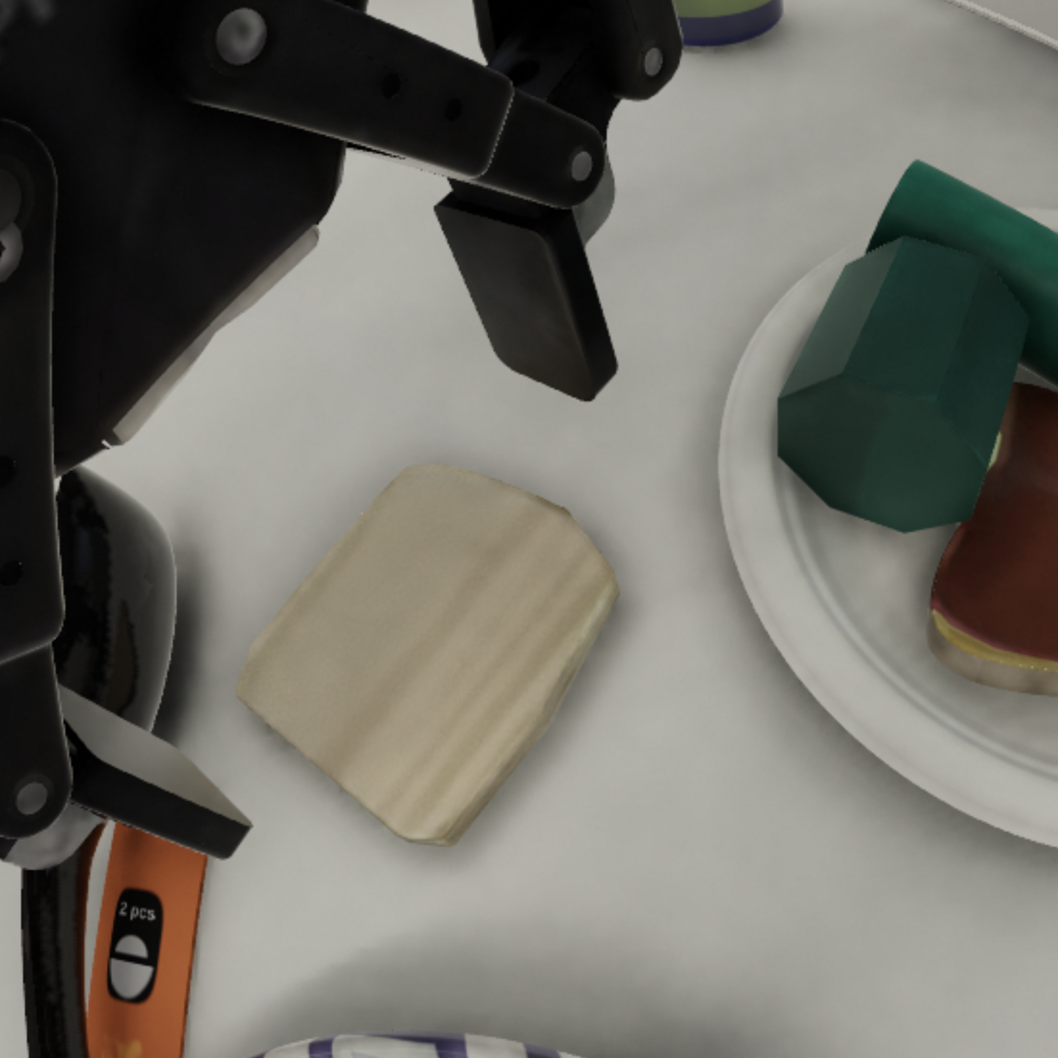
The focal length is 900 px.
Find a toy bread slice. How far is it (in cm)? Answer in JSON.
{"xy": [456, 569], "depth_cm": 17.8}
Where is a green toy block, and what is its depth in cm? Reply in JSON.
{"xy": [882, 432], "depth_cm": 14.4}
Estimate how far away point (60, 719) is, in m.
0.08
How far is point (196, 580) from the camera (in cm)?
20.0
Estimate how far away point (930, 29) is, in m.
0.24
